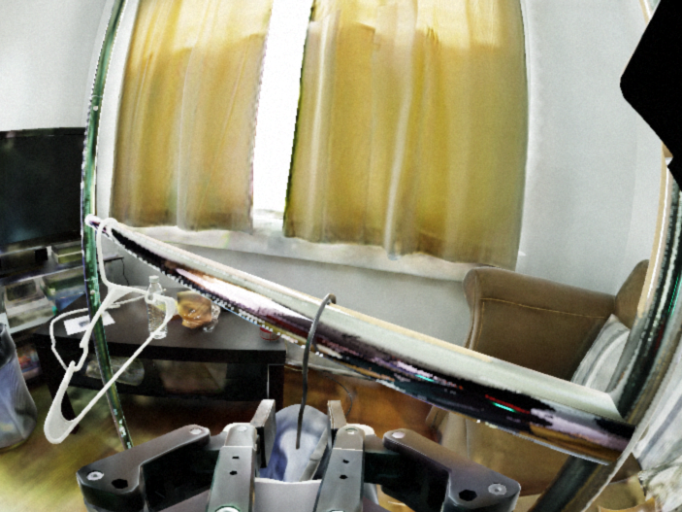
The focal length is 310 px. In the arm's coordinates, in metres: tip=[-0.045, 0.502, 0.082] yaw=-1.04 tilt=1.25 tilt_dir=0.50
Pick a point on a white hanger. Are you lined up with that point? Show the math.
White hanger: at (54, 435)
Spot straight below the gripper: (297, 464)
Gap right in the image ≈ -0.290 m
Gap up in the image ≈ 0.050 m
Image right, in the arm's axes = (cos(yaw), sin(yaw)) = (cos(-1.04), sin(-1.04)) = (0.506, -0.862)
Image up, in the arm's axes = (-sin(yaw), cos(yaw)) = (0.862, 0.506)
Move = gap right × image right + gap up × image up = -0.290 × (0.506, -0.862) + 0.050 × (0.862, 0.506) = (-0.104, 0.275) m
Goal = tip + move = (-0.045, 0.502) + (-0.104, 0.275) = (-0.149, 0.777) m
Distance to move = √((-0.104)² + 0.275²) = 0.294 m
Lined up (within 0.02 m)? 0.294 ≥ 0.02, so no
